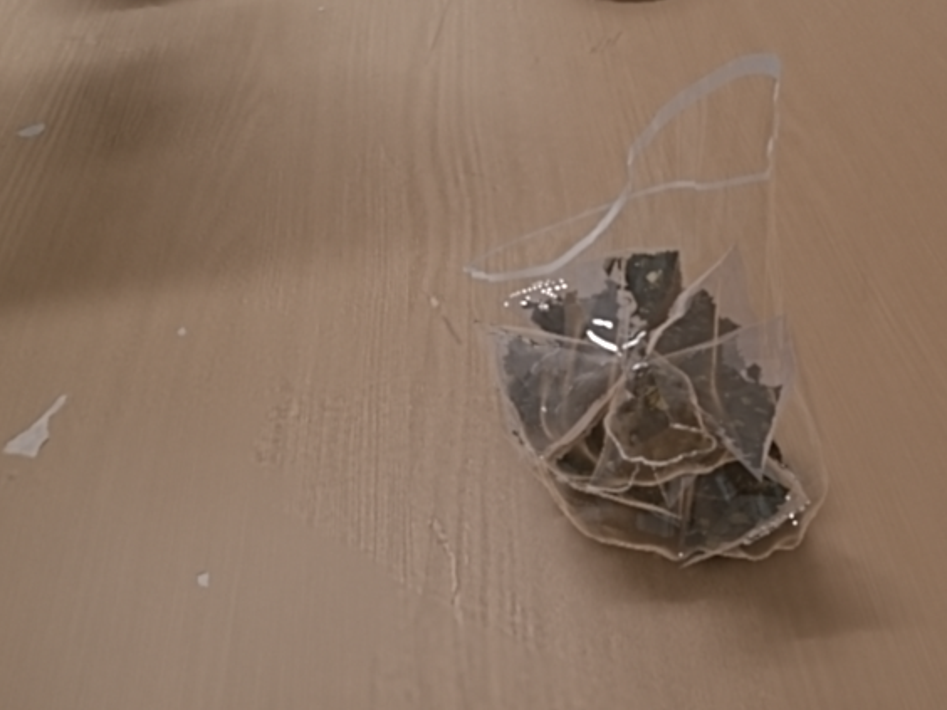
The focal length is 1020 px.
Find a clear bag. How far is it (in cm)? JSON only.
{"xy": [677, 329], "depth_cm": 25.0}
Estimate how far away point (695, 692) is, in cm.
31.9
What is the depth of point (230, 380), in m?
0.43
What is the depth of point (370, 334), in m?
0.45
